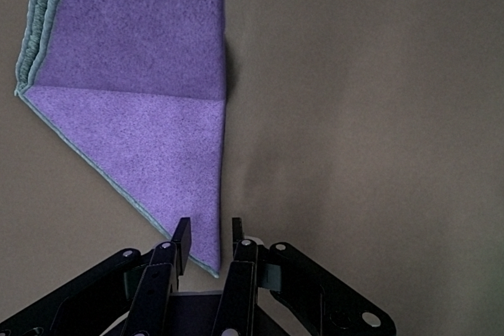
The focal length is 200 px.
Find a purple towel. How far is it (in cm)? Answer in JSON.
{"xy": [117, 97], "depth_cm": 16.4}
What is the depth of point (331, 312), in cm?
7.0
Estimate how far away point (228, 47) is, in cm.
17.4
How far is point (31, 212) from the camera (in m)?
0.180
